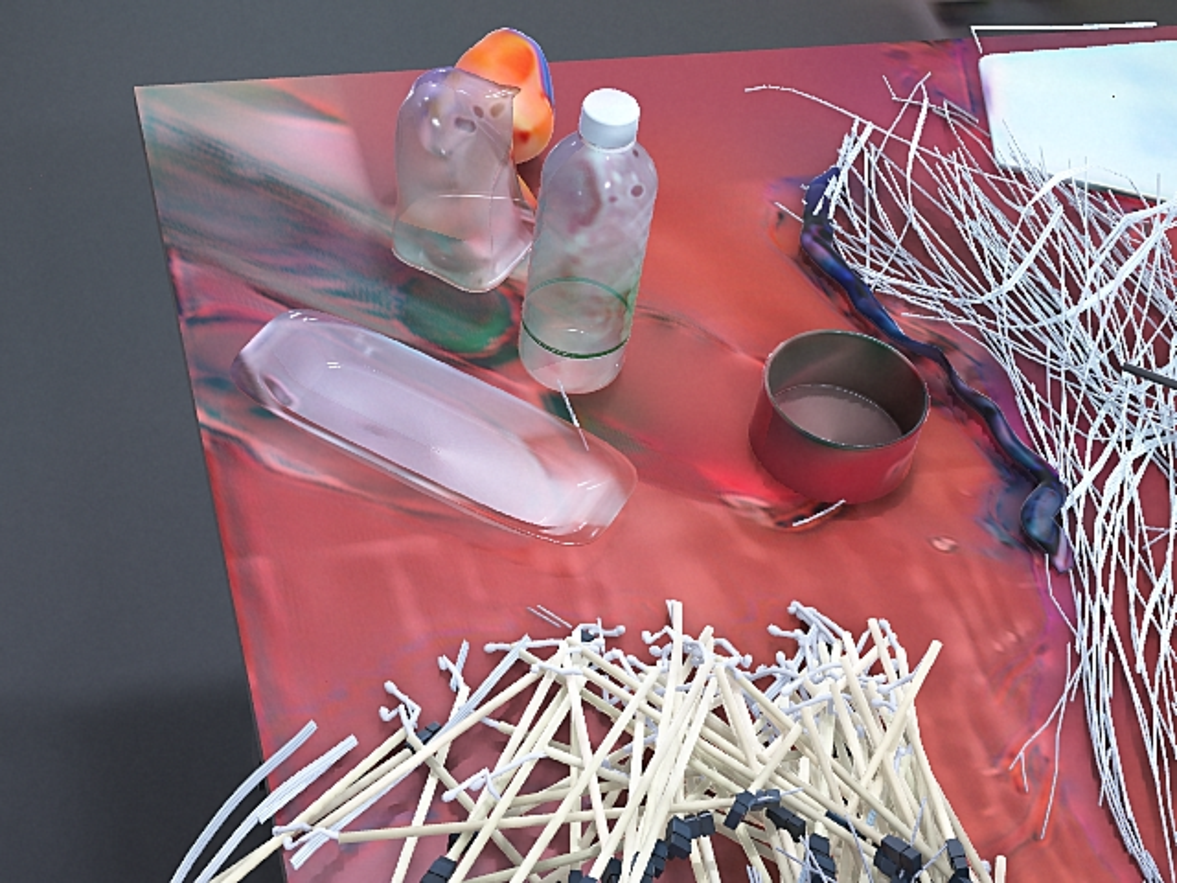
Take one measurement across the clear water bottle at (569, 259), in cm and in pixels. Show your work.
Actual size ≈ 6.6 cm
Edge pixels: (529, 252), (641, 273)
Size in the image = √((641 − 529)² + (273 − 252)²) = 114 px
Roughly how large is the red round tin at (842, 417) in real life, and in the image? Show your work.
Actual size ≈ 9.7 cm
Edge pixels: (758, 395), (919, 437)
Size in the image = √((919 − 758)² + (437 − 395)²) = 166 px
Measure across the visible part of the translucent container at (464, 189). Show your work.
Actual size ≈ 13.6 cm
Edge pixels: (462, 290), (467, 72)
Size in the image = √((467 − 462)² + (290 − 72)²) = 218 px
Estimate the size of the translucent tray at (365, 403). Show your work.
Actual size ≈ 24.4 cm
Edge pixels: (250, 340), (617, 515)
Size in the image = √((617 − 250)² + (515 − 340)²) = 407 px
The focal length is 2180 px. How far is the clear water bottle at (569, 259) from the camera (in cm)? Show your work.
Distance = focal length × actual size ÷ size in the image = 2180 × 6.6 ÷ 114 = 126.2 cm
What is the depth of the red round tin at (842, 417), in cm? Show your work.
Distance = focal length × actual size ÷ size in the image = 2180 × 9.7 ÷ 166 = 127.4 cm
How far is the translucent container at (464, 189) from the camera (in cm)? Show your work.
Distance = focal length × actual size ÷ size in the image = 2180 × 13.6 ÷ 218 = 136.0 cm
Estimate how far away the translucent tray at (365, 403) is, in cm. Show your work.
Distance = focal length × actual size ÷ size in the image = 2180 × 24.4 ÷ 407 = 130.7 cm
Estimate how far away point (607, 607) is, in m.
1.207
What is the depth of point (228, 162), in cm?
142.5
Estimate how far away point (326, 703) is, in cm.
113.9
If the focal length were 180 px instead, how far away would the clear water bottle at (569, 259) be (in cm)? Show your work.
Distance = focal length × actual size ÷ size in the image = 180 × 6.6 ÷ 114 = 10.4 cm
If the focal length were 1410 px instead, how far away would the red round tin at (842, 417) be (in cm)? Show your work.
Distance = focal length × actual size ÷ size in the image = 1410 × 9.7 ÷ 166 = 82.4 cm
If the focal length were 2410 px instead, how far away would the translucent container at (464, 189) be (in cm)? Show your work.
Distance = focal length × actual size ÷ size in the image = 2410 × 13.6 ÷ 218 = 150.3 cm
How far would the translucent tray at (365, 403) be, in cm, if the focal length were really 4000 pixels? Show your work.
Distance = focal length × actual size ÷ size in the image = 4000 × 24.4 ÷ 407 = 239.8 cm
